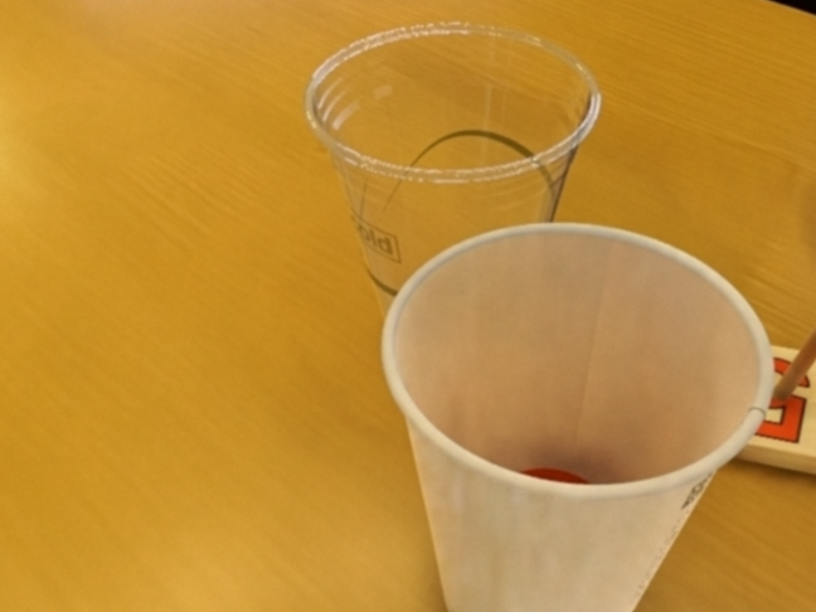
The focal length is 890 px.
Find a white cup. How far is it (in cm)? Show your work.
Pixel: (615, 346)
Edge pixels: (438, 568), (658, 241)
Apparent size = sqrt((658 - 438)^2 + (568 - 241)^2) = 394 px
Actual size: about 10.3 cm
Distance = focal length * actual size / apparent size = 890 * 10.3 / 394 = 23.3 cm
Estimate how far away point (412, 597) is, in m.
0.281
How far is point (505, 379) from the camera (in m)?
0.263
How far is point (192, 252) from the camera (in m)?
0.404
